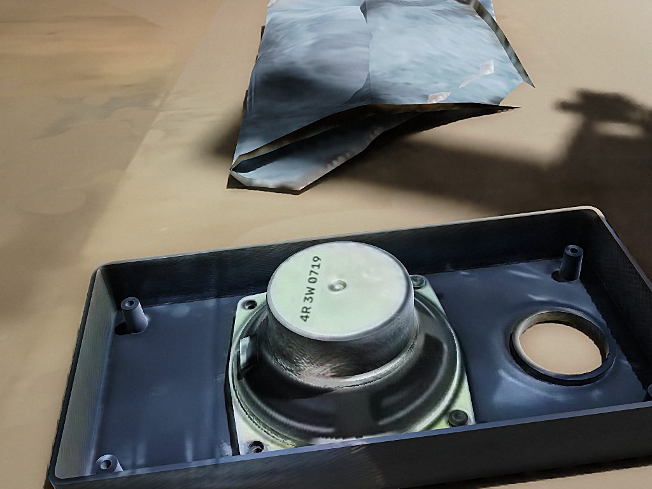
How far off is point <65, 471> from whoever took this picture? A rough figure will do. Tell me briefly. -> Somewhere near 17 centimeters.
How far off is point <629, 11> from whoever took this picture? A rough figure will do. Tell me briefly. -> Somewhere near 39 centimeters.
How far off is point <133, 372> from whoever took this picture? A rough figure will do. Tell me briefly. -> Somewhere near 21 centimeters.
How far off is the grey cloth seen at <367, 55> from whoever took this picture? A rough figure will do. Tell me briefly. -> Somewhere near 34 centimeters.
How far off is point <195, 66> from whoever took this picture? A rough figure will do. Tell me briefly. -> Somewhere near 38 centimeters.
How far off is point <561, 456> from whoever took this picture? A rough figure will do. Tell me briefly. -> Somewhere near 17 centimeters.
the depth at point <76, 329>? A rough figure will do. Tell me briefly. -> 23 centimeters.
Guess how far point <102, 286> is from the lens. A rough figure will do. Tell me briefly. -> Approximately 22 centimeters.
